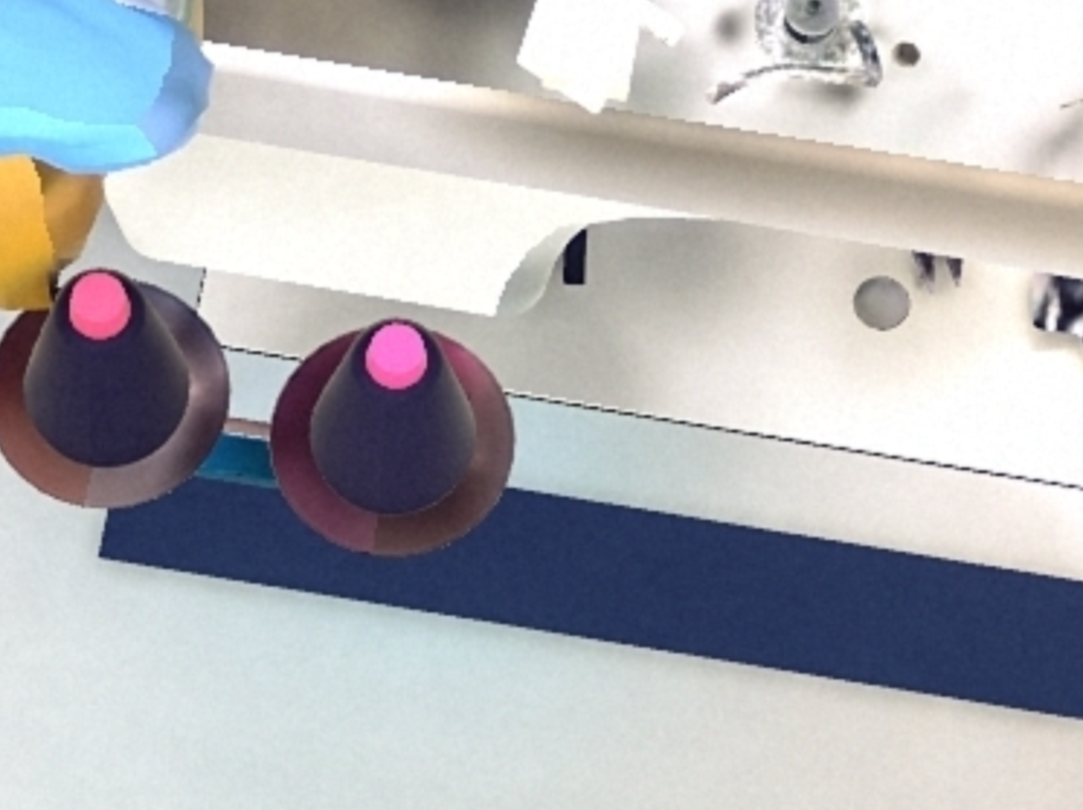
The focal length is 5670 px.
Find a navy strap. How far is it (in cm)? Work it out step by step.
Pixel: (587, 564)
Opposite edges: (854, 681), (876, 546)
Size in the image = √((876 − 854)² + (681 − 546)²) = 137 px
Actual size ≈ 5.8 cm
Depth = focal length × actual size ÷ size in the image = 5670 × 5.8 ÷ 137 = 240.0 cm
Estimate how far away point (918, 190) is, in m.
2.160
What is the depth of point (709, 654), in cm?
229.7
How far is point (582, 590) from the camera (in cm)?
230.5
